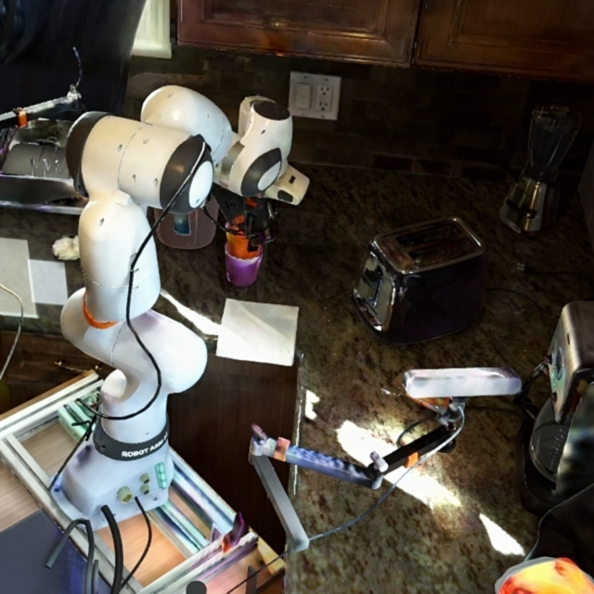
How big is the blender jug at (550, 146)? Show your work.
Actual size ≈ 14.6 cm
Opposite edges: (545, 171), (559, 105)
Size in the image = sqrt((559 - 545)^2 + (171 - 105)^2) = 67 px
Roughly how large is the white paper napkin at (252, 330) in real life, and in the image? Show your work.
Actual size ≈ 15.4 cm
Opposite edges: (219, 327), (295, 336)
Size in the image = sqrt((295 - 219)^2 + (336 - 327)^2) = 77 px
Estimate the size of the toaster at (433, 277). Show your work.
Actual size ≈ 28.7 cm
Opposite edges: (351, 299), (488, 264)
Size in the image = sqrt((488 - 351)^2 + (299 - 264)^2) = 141 px
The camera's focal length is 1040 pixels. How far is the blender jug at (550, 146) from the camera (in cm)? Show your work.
Depth = focal length * actual size / size in the image = 1040 * 14.6 / 67 = 226.6 cm
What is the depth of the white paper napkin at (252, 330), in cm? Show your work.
Depth = focal length * actual size / size in the image = 1040 * 15.4 / 77 = 208.0 cm
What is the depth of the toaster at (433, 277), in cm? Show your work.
Depth = focal length * actual size / size in the image = 1040 * 28.7 / 141 = 211.7 cm
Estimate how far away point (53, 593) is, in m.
1.680
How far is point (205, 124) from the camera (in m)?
1.532
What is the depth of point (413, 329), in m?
2.064
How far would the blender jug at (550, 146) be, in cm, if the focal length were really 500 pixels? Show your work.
Depth = focal length * actual size / size in the image = 500 * 14.6 / 67 = 109.0 cm
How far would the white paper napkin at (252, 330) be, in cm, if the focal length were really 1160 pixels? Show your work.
Depth = focal length * actual size / size in the image = 1160 * 15.4 / 77 = 232.0 cm
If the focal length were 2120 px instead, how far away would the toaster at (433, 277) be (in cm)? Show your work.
Depth = focal length * actual size / size in the image = 2120 * 28.7 / 141 = 431.5 cm
